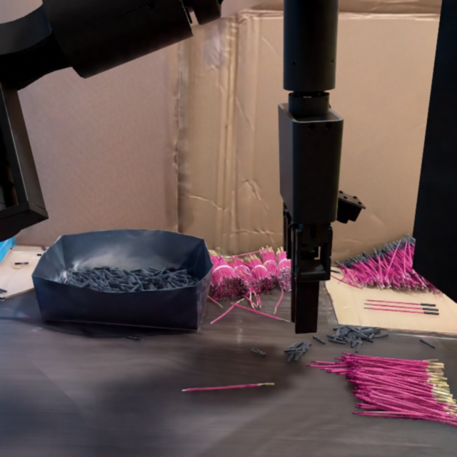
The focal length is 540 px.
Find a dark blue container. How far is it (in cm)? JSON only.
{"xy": [162, 312], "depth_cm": 64.1}
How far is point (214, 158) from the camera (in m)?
0.881
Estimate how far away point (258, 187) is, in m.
0.884
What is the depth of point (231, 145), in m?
0.876
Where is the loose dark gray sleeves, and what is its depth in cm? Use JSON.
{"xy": [352, 336], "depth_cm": 64.9}
